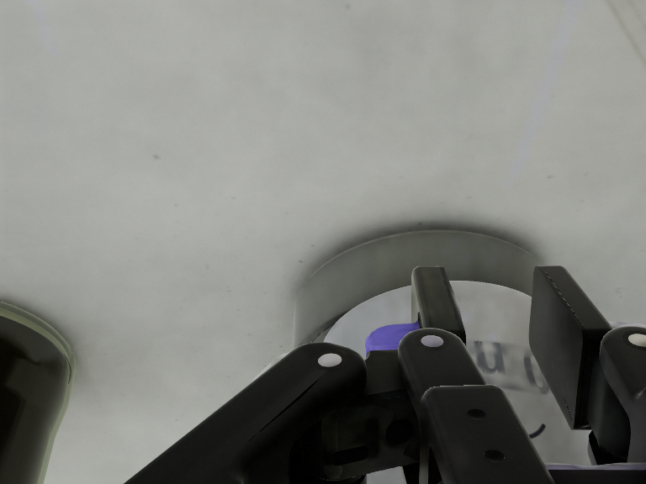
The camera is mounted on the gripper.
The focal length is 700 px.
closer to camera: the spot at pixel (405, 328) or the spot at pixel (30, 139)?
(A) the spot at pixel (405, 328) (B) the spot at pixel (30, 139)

A

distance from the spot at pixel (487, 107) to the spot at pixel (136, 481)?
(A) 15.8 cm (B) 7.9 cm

A

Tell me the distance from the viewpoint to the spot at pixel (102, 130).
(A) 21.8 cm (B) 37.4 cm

A

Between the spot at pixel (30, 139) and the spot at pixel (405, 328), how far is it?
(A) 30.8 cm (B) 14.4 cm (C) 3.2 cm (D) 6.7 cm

B

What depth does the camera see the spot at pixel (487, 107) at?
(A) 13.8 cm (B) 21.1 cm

B

